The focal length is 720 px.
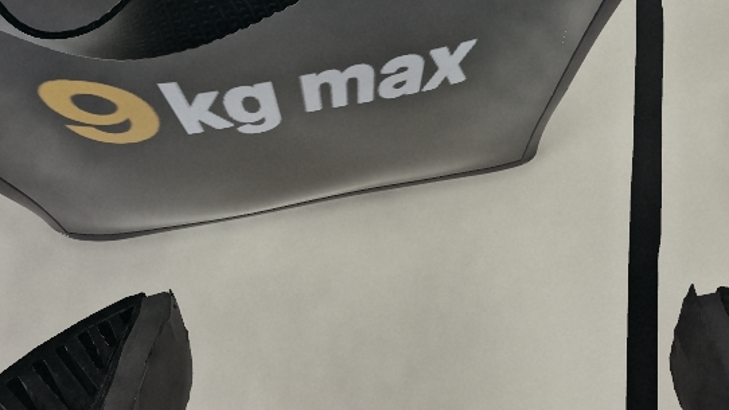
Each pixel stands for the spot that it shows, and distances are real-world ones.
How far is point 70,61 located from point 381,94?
0.110m

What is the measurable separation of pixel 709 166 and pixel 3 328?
1.459ft

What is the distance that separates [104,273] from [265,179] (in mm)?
150

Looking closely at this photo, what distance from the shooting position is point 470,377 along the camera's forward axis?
0.417 metres

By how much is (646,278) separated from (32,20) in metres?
0.365

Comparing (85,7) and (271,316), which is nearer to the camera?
(85,7)

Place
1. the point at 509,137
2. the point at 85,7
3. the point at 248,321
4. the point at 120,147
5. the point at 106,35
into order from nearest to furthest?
the point at 106,35
the point at 85,7
the point at 120,147
the point at 509,137
the point at 248,321

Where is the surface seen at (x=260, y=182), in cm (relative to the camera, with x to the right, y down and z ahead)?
(-5.0, -1.1, 35.0)

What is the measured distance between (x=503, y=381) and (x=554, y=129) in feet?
0.547

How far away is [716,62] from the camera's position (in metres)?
0.480

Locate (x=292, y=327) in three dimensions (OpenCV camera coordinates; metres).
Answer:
(-0.042, 0.072, 0.427)

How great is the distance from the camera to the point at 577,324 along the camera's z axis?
425 mm

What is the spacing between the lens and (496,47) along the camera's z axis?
0.865ft

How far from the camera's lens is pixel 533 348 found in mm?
421

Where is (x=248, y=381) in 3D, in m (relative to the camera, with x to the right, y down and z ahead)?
(-0.066, 0.100, 0.418)

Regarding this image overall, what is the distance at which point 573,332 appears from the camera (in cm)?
42.4

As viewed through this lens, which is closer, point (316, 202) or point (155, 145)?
point (155, 145)

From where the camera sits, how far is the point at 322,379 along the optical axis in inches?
16.45

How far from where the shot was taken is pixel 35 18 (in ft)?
0.650

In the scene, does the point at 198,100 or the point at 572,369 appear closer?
the point at 198,100

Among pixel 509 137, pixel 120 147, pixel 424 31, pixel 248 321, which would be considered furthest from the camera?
pixel 248 321

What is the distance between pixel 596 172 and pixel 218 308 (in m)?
0.251

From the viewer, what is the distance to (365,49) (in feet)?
0.781
